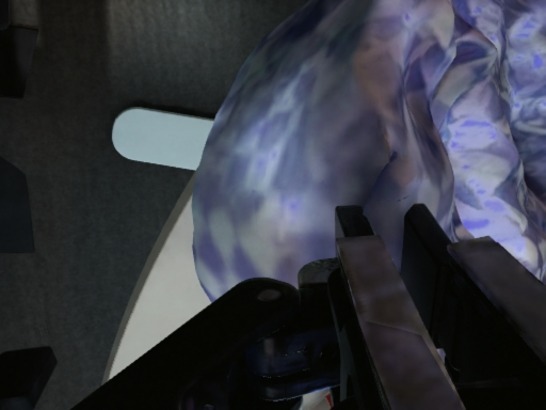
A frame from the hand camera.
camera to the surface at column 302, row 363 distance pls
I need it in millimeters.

120mm

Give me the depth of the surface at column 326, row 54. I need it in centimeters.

18.8cm

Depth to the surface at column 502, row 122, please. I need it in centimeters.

25.1cm

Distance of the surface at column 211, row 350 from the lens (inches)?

4.0in

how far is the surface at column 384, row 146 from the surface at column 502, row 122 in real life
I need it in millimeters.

110mm

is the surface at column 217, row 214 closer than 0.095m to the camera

No

